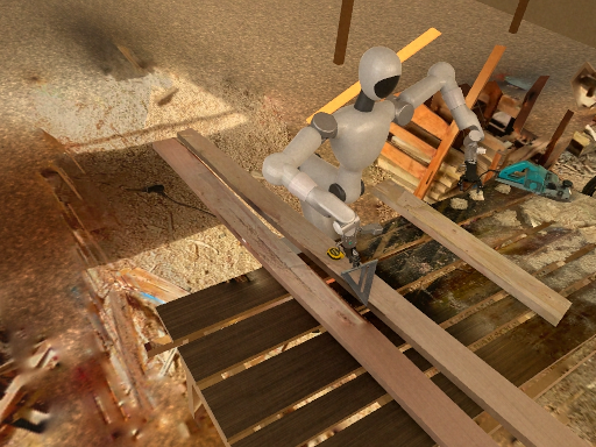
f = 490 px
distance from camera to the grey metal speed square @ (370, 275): 1.98 m
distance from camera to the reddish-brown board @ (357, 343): 1.72 m
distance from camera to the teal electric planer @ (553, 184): 2.61 m
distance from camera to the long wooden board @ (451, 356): 1.72 m
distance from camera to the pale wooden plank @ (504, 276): 2.05 m
